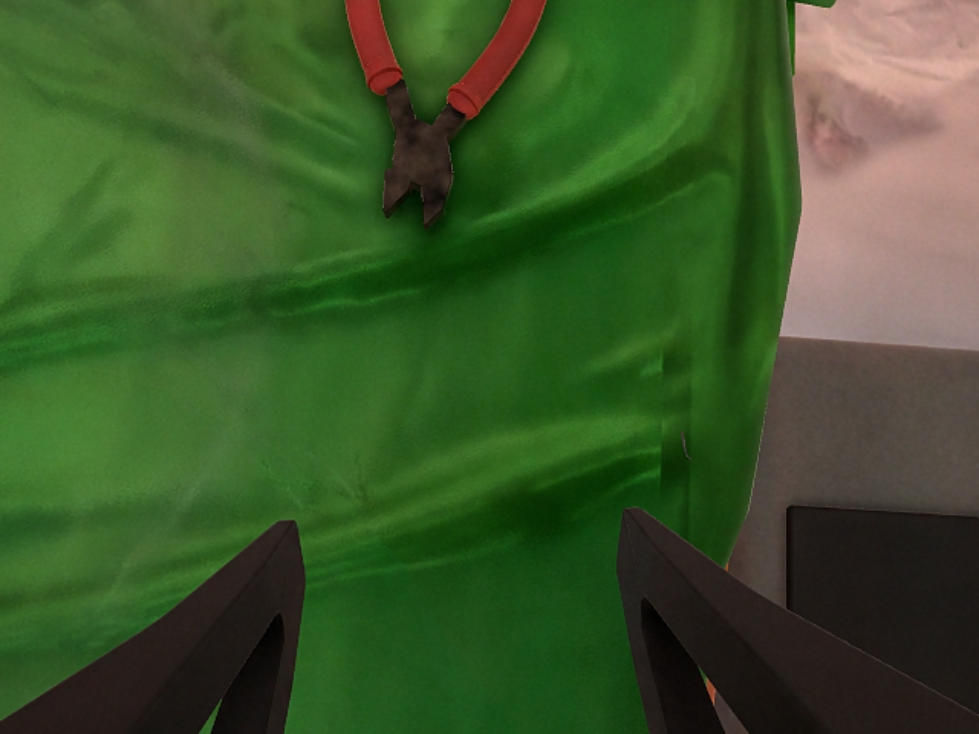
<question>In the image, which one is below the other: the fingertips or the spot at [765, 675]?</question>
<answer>The spot at [765, 675]</answer>
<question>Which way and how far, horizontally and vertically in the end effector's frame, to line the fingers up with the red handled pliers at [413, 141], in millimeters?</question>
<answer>Left 17 millimeters, up 26 millimeters</answer>
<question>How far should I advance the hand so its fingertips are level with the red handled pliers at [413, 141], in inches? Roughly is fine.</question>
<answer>9 inches</answer>
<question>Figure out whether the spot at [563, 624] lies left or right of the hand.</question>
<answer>Right</answer>
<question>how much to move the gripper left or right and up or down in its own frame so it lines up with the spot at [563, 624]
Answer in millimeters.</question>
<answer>Right 44 millimeters, down 160 millimeters</answer>
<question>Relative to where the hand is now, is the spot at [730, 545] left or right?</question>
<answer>Right</answer>
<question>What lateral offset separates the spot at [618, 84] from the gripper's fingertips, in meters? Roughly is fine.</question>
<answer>Right 0.08 meters</answer>
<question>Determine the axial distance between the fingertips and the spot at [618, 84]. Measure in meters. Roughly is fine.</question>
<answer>0.27 meters</answer>
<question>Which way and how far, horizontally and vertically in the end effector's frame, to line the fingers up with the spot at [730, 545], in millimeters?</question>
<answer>Right 125 millimeters, down 139 millimeters</answer>
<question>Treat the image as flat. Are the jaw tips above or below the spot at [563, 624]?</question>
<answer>Above</answer>
